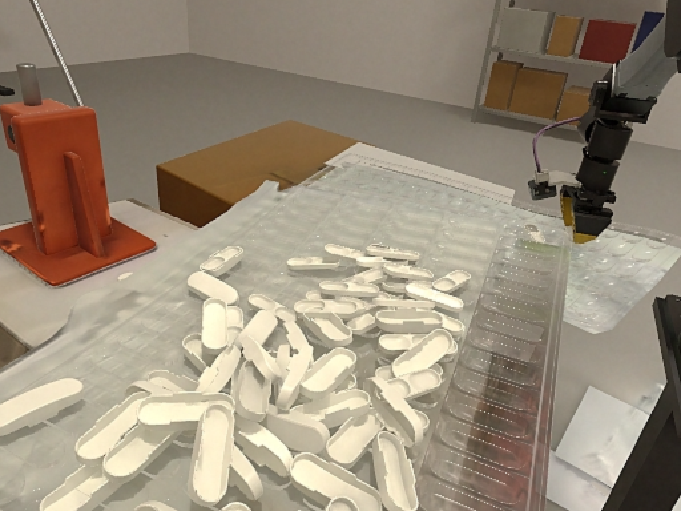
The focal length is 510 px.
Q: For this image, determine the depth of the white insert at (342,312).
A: 0.495 meters.
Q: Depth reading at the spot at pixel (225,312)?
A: 0.489 meters.
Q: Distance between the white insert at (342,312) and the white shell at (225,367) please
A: 0.134 meters.
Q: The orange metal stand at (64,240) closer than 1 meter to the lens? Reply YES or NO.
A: YES.
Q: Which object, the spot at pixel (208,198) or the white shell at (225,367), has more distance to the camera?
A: The spot at pixel (208,198).
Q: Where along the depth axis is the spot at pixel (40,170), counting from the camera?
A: 0.645 meters.
